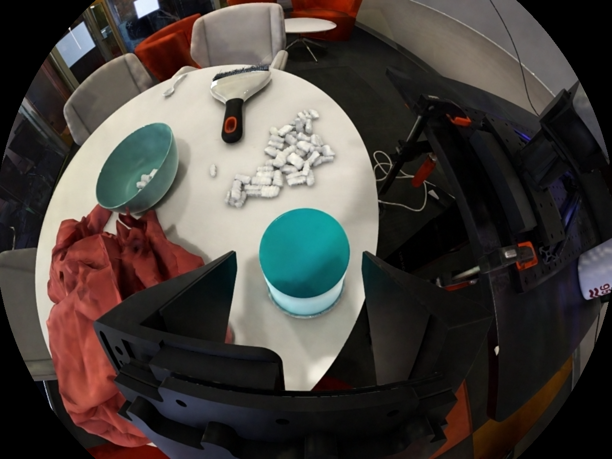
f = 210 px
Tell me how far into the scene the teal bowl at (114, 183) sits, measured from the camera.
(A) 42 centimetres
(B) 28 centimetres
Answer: (B)
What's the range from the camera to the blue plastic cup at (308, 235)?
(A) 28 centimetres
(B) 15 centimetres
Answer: (B)
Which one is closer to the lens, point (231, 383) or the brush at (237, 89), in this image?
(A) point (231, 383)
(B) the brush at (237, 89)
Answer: (A)
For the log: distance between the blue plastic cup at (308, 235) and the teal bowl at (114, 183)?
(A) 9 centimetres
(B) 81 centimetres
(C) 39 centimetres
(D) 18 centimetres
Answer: (C)
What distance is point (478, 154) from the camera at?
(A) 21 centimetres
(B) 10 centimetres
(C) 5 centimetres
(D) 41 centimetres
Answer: (A)
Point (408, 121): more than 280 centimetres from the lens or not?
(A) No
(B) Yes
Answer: (A)
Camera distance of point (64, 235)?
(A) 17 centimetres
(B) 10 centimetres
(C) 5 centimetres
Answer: (A)
